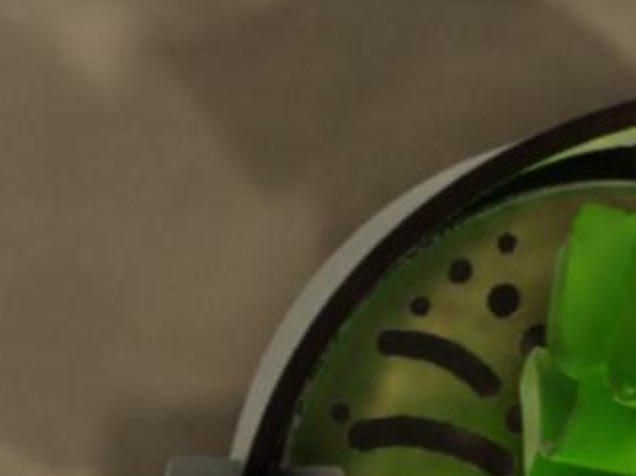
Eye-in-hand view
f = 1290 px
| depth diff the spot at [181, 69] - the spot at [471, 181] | 50 millimeters |
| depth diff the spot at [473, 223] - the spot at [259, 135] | -21 millimeters |
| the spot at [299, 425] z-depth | 131 millimeters |
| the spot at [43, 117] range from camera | 151 millimeters |
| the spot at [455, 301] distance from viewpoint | 133 millimeters |
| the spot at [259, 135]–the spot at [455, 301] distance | 35 millimeters |
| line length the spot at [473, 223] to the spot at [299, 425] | 27 millimeters |
